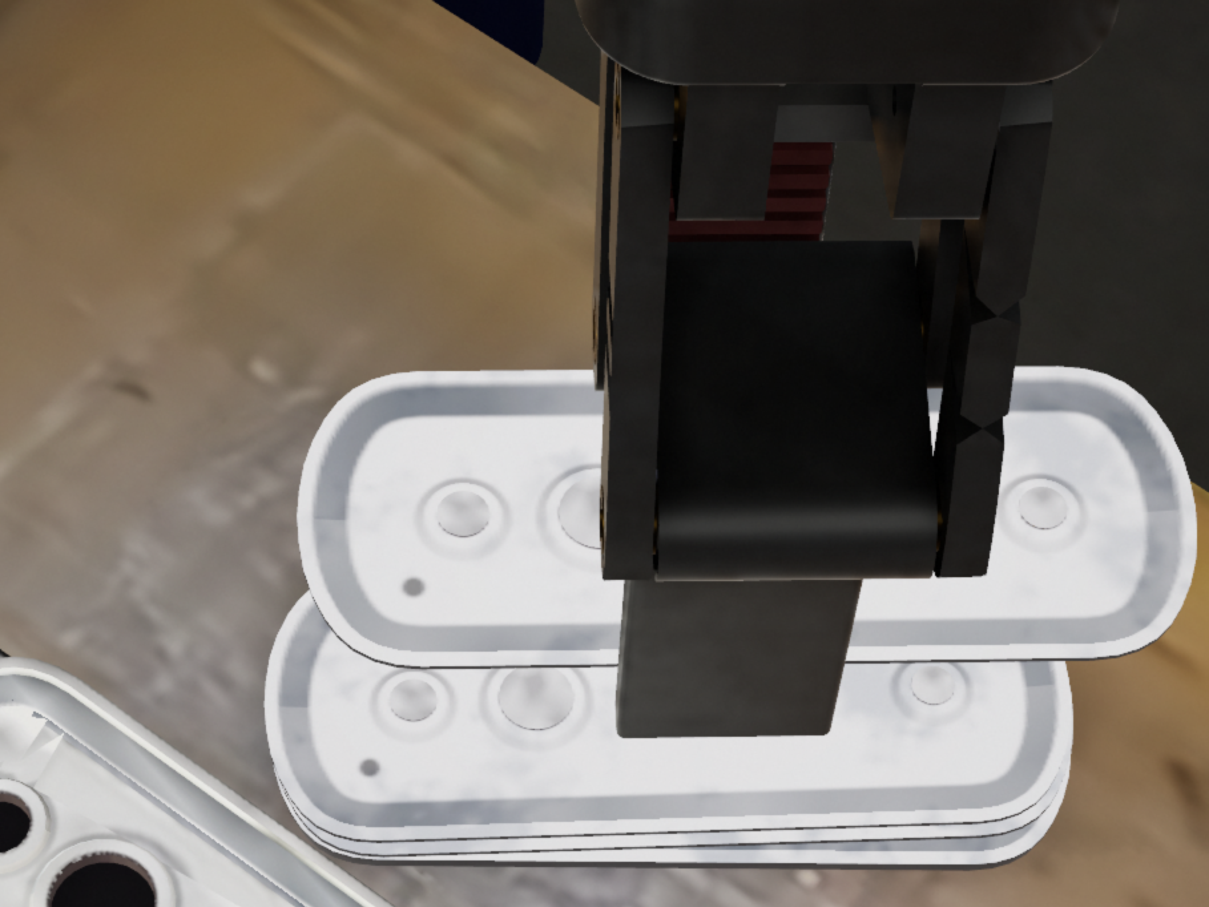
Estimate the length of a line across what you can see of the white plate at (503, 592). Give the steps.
True size ~ 2.9 cm
Edges: (297, 522), (559, 518)
Apparent size = sqrt((559 - 297)**2 + (522 - 518)**2) = 262 px
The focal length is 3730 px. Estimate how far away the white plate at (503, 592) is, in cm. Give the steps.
Depth = focal length * true size / apparent size = 3730 * 2.9 / 262 = 41.3 cm
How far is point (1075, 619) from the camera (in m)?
0.407
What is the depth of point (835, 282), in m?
0.327
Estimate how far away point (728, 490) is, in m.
0.315
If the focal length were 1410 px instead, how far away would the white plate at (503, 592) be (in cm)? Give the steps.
Depth = focal length * true size / apparent size = 1410 * 2.9 / 262 = 15.6 cm
